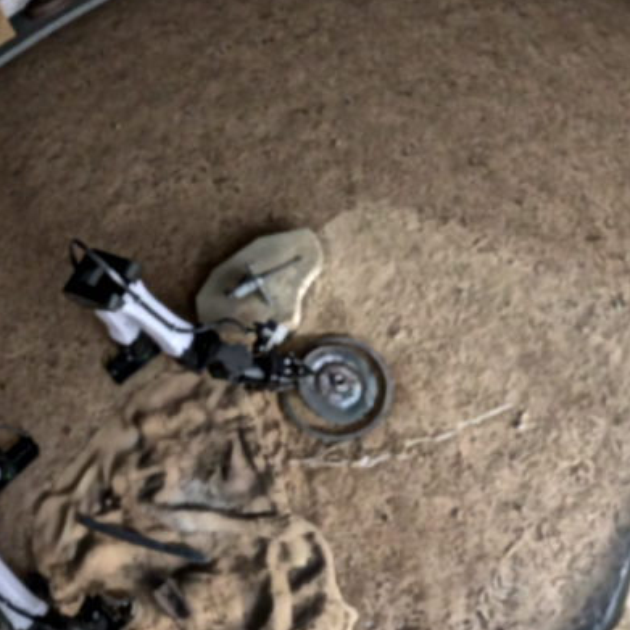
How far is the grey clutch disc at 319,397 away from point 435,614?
0.53 metres.
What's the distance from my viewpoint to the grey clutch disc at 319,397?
1.08 metres.
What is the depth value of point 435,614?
0.90 metres.
